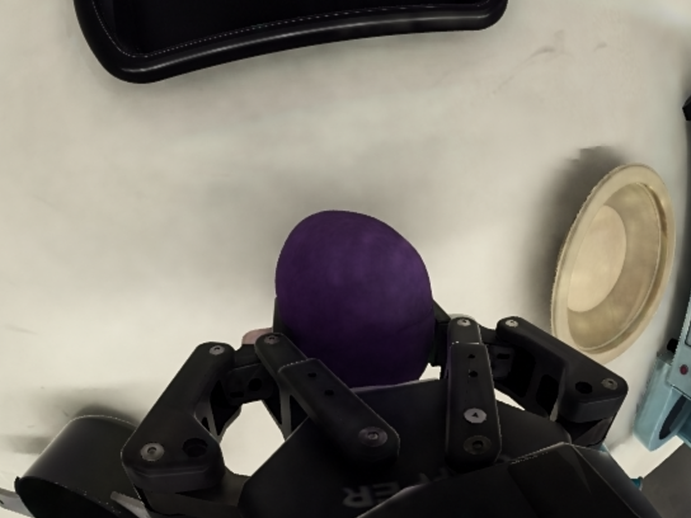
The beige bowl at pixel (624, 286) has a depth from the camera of 26.5 cm.
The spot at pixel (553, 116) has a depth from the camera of 21.6 cm.
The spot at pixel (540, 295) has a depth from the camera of 25.4 cm.
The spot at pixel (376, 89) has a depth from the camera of 19.2 cm.
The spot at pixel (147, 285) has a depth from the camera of 20.1 cm.
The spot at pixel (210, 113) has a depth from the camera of 18.0 cm.
